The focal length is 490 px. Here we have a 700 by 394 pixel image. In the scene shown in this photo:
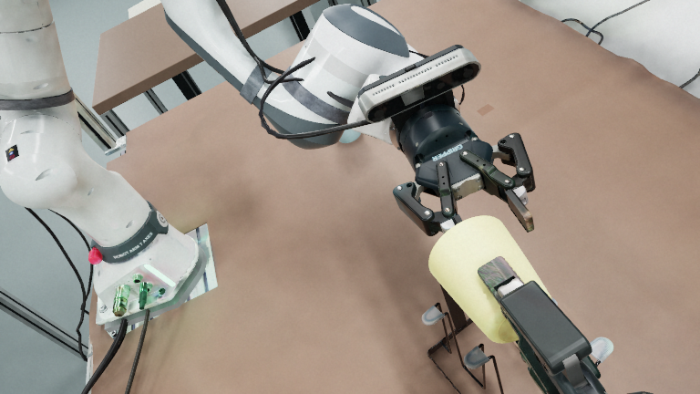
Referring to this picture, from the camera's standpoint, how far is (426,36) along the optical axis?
1.307 metres

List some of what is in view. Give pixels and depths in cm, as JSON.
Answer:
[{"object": "black cup holder", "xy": [458, 315], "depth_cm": 69.6}]

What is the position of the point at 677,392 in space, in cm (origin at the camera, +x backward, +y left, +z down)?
(-58.3, -38.7, 23.1)

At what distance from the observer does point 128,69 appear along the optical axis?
6.130ft

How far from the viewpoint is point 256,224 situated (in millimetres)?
1034

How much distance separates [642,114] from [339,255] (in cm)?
59.9

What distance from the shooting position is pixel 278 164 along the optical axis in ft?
3.769

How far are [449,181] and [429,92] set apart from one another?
3.56 inches

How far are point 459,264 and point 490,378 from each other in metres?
0.345

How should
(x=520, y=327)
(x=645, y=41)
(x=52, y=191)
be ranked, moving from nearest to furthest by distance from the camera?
(x=520, y=327) < (x=52, y=191) < (x=645, y=41)

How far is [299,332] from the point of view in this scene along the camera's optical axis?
0.819 meters

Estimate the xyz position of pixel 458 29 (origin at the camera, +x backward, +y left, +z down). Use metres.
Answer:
(-1.274, -0.281, -0.432)

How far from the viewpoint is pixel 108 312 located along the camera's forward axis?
3.131 feet

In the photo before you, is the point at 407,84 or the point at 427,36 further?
the point at 427,36

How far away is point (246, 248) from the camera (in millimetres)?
997

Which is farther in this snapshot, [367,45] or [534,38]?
[534,38]

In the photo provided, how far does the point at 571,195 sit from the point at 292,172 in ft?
1.901

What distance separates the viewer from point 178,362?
33.96 inches
